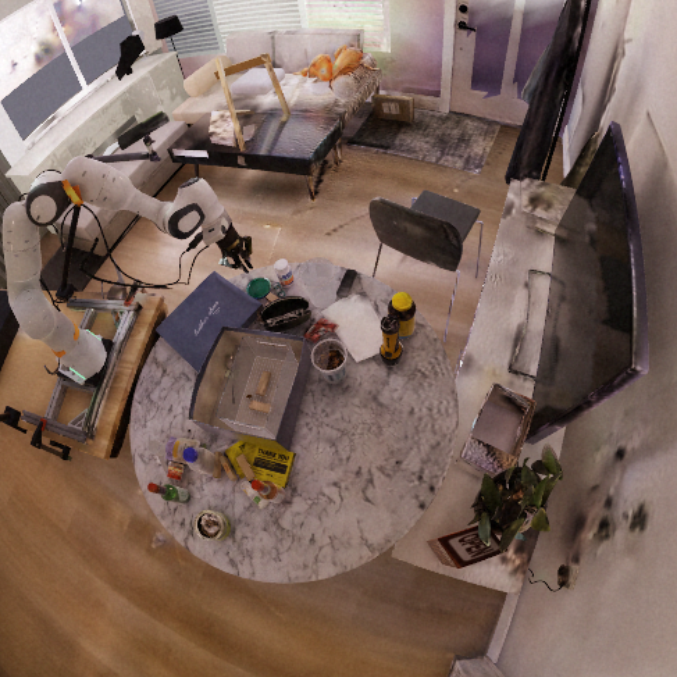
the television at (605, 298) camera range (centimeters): 78.1
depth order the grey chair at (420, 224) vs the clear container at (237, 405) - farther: grey chair
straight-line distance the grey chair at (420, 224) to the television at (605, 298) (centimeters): 79.6
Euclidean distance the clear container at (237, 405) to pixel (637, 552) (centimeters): 113.3
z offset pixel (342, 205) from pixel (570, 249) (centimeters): 143.0
